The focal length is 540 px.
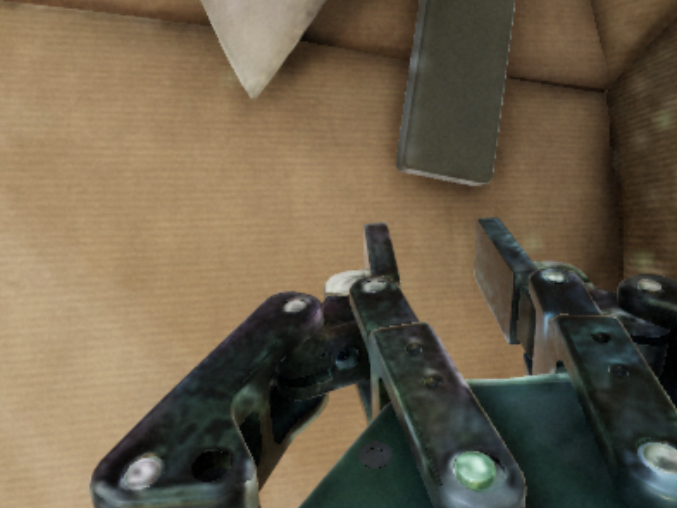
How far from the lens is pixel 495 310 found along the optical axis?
0.155m

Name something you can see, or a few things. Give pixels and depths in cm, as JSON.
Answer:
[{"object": "dark grey block", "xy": [445, 90], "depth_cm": 22.7}]

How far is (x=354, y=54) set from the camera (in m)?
0.240

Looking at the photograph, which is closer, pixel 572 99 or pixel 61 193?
pixel 61 193

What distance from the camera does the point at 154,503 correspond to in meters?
0.079

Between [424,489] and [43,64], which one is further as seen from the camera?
[43,64]

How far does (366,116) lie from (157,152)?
9.1 centimetres

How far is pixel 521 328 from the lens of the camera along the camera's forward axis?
0.138 m

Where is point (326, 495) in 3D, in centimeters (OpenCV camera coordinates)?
(-0.2, 3.3, 8.1)

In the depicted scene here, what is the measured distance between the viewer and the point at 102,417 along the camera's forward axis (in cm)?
20.8

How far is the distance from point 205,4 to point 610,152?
0.671 feet

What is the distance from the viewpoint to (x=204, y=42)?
0.223m

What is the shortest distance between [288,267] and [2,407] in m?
0.113

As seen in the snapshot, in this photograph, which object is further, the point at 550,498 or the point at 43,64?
the point at 43,64

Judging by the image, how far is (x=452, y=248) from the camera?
248 mm

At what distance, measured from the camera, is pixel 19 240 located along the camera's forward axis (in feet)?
0.663

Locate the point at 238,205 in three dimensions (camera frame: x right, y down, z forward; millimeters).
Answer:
(-41, -21, 223)
